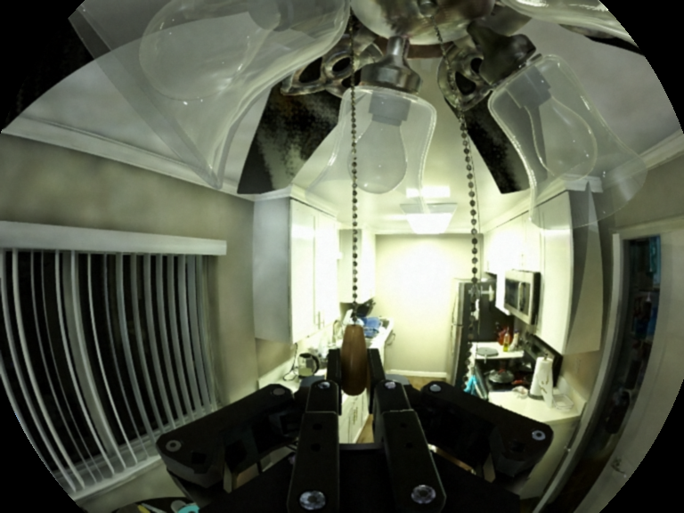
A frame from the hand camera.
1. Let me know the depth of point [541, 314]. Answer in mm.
About 1370 mm from the camera.
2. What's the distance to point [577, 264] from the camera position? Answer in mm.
Close to 1018 mm.
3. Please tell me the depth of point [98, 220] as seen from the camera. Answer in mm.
Roughly 678 mm from the viewpoint.
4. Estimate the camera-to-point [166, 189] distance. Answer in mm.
Somewhere near 1020 mm.
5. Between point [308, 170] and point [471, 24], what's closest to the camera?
Point [471, 24] sits closer.
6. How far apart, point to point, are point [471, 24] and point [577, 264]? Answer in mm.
Around 1605 mm, point to point.
